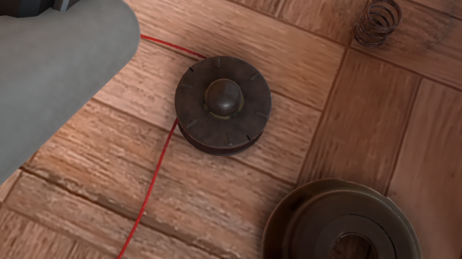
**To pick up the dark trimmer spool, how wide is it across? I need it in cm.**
About 5.5 cm.

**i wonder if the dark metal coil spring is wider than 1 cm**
yes

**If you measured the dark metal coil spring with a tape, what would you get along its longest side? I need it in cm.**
About 3.4 cm.

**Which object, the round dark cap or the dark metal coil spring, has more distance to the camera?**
The farther one is the dark metal coil spring.

